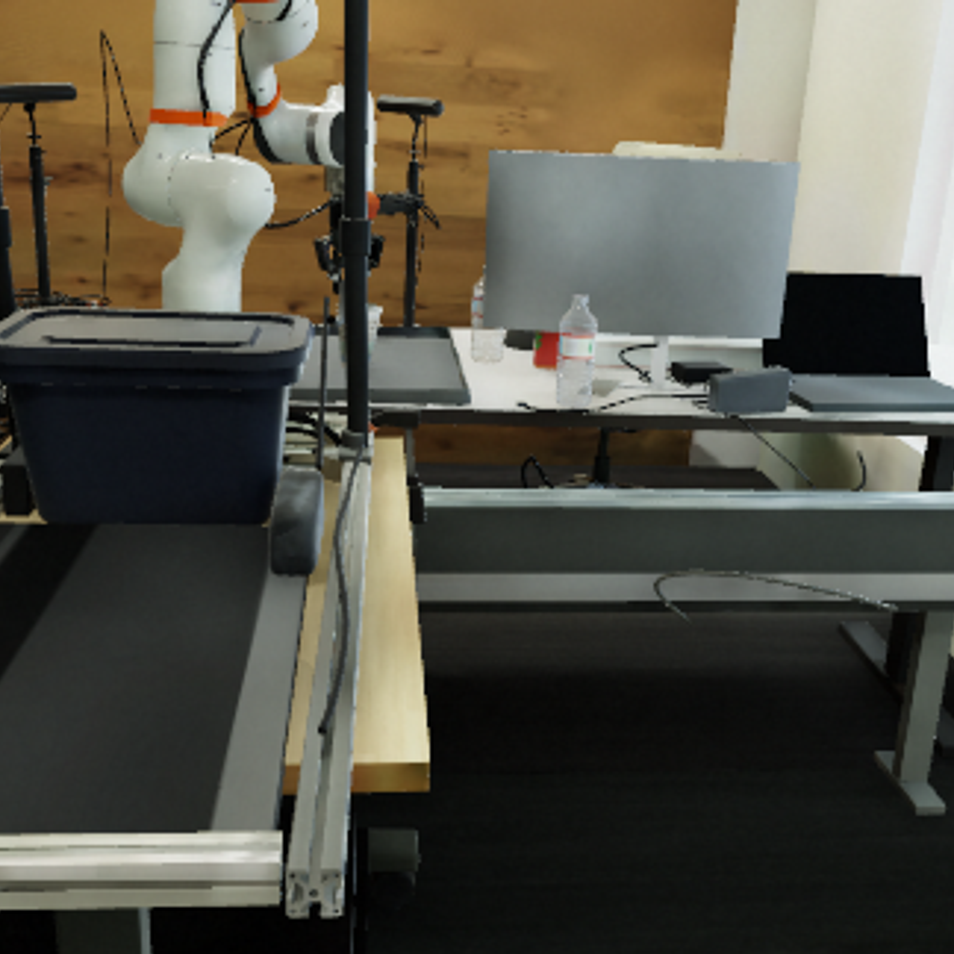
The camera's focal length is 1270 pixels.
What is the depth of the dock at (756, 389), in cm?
241.3
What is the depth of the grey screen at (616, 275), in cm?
240.8
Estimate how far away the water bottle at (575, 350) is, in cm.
224.4
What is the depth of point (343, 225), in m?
1.71
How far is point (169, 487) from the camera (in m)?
1.57
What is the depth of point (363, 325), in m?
1.75
